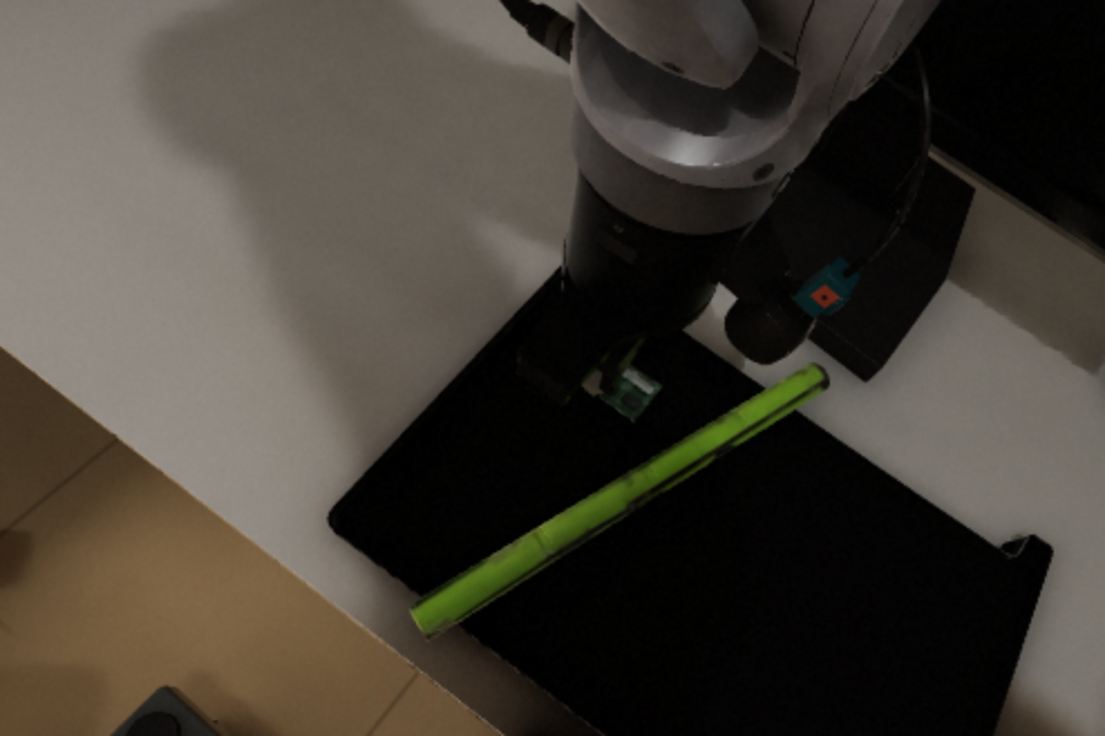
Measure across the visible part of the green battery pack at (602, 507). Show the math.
Physical size ≈ 26.3 cm
Opposite edges: (416, 624), (825, 369)
Size in the image = sqrt((825 - 416)^2 + (624 - 369)^2) = 482 px
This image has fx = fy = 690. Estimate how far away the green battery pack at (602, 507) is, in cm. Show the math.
Depth = focal length * physical size / size in the image = 690 * 26.3 / 482 = 37.6 cm
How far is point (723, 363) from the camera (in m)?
0.427
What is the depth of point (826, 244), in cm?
46.3
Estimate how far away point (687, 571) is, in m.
0.373
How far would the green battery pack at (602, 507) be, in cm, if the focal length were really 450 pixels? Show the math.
Depth = focal length * physical size / size in the image = 450 * 26.3 / 482 = 24.6 cm
